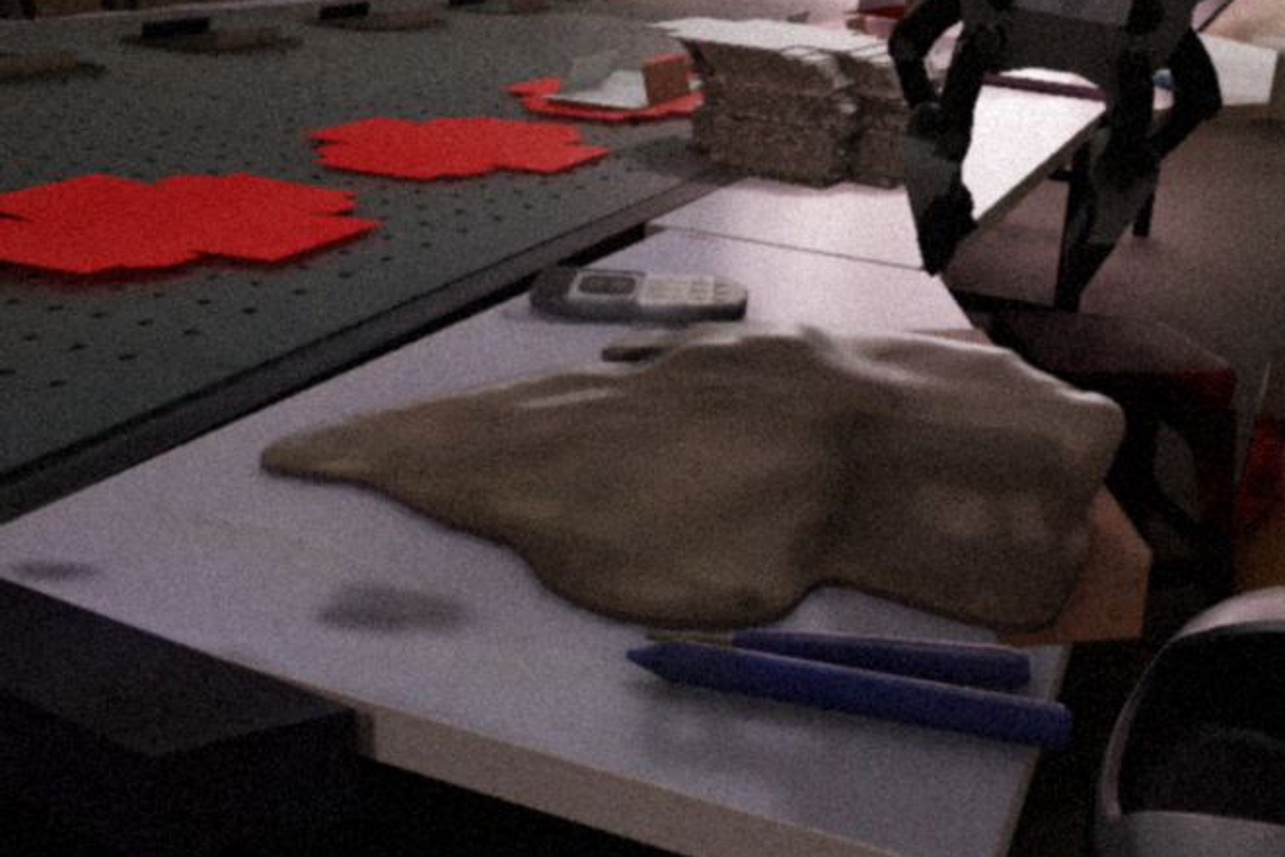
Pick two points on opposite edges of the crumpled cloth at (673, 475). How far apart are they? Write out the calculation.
Physical span ≈ 26.7 cm
Endpoints: (274, 473), (1105, 478)
Apparent span = √((1105 − 274)² + (478 − 473)²) = 831 px
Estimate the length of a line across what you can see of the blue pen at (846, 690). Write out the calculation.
Physical span ≈ 10.4 cm
Endpoints: (627, 653), (1070, 729)
Apparent span = √((1070 − 627)² + (729 − 653)²) = 449 px
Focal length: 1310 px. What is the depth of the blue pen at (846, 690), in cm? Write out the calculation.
Depth = focal length × physical span ÷ apparent span = 1310 × 10.4 ÷ 449 = 30.3 cm
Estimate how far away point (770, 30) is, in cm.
91.7
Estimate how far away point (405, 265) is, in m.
0.623
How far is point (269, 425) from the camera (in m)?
0.447
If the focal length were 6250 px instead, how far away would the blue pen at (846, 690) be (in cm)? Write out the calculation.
Depth = focal length × physical span ÷ apparent span = 6250 × 10.4 ÷ 449 = 144.8 cm
